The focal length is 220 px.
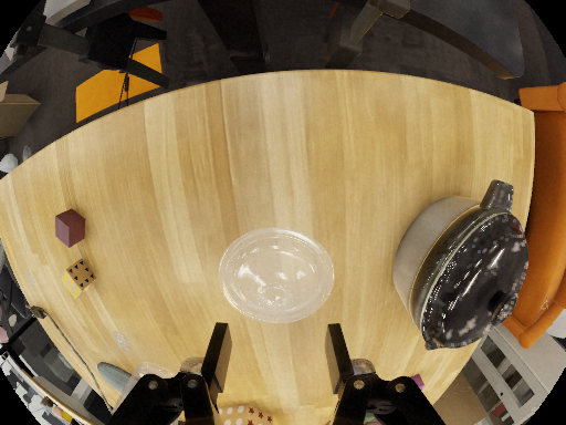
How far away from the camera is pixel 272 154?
0.151 m

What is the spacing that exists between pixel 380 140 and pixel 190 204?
5.98 inches

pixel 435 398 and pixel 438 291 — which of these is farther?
pixel 435 398

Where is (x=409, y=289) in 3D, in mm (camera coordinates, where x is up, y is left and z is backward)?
(-57, -94, -139)

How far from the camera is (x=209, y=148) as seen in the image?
14.9 cm

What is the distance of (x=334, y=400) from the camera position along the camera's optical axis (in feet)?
0.833

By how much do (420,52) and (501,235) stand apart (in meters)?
1.112

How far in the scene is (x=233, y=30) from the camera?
0.890ft

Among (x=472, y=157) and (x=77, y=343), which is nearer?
(x=472, y=157)

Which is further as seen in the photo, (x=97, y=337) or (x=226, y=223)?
(x=97, y=337)

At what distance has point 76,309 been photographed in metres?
0.204

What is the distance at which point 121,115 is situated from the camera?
0.138 metres

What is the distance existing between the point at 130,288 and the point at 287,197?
0.189 metres

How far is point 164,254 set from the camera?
174 millimetres

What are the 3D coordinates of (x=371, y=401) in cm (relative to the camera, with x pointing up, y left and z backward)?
(-8.2, -3.9, -6.6)

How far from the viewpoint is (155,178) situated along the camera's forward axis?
15.4 cm

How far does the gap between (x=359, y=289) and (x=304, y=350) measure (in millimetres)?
96
